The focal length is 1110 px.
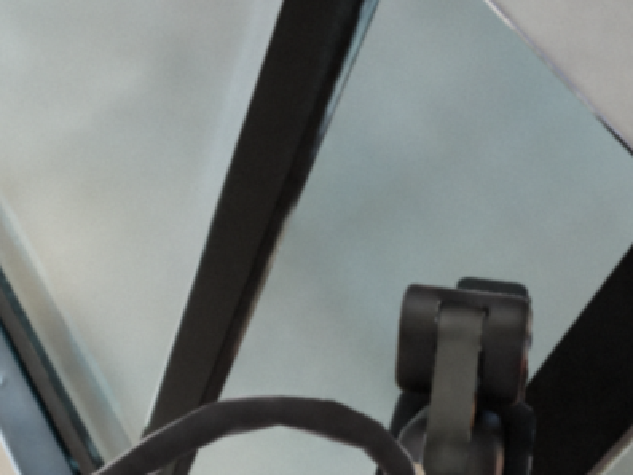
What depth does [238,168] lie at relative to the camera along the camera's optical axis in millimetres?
424

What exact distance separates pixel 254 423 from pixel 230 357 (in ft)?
1.132

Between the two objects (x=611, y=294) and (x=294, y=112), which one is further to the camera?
(x=294, y=112)

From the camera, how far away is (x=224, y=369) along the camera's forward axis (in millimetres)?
489

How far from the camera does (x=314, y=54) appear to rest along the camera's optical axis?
0.365 m

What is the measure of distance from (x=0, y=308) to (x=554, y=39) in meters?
0.538

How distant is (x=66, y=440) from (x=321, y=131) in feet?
1.200

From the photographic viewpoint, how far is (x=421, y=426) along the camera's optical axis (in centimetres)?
23.7

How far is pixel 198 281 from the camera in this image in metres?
0.475

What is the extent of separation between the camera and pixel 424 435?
236 millimetres

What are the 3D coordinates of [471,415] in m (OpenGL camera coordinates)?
(0.033, -0.038, -0.237)

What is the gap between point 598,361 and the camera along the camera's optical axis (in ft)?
1.042

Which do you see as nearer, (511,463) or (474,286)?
(511,463)

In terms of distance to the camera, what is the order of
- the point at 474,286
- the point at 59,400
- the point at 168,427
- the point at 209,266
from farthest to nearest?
1. the point at 59,400
2. the point at 209,266
3. the point at 474,286
4. the point at 168,427

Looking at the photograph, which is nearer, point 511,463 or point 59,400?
point 511,463

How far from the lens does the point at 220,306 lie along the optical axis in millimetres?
464

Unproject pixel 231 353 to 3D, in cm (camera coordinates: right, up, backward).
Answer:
(-3.7, -5.0, -48.1)

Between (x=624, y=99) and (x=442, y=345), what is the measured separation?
6.7 centimetres

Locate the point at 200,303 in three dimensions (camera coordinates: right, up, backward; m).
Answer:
(-0.050, -0.029, -0.479)

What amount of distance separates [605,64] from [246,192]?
0.199m

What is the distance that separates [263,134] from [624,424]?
0.165 m

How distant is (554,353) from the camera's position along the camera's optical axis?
0.332 metres

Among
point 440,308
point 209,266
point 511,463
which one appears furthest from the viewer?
point 209,266
